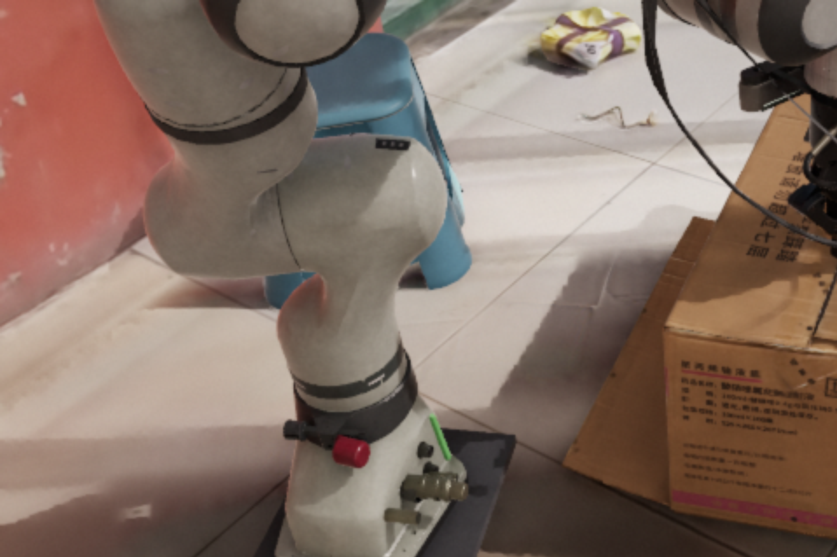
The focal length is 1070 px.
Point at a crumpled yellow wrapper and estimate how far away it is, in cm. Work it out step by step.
Location: (608, 30)
Opposite edges: (546, 57), (630, 17)
Apparent span = √((630 - 546)² + (57 - 17)²) = 93 px
Real span ≈ 17.7 cm
Distance from the camera = focal length × real span / apparent span = 1070 × 17.7 / 93 = 203.6 cm
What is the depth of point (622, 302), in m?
1.487
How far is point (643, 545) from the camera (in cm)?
118.4
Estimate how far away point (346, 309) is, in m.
0.932
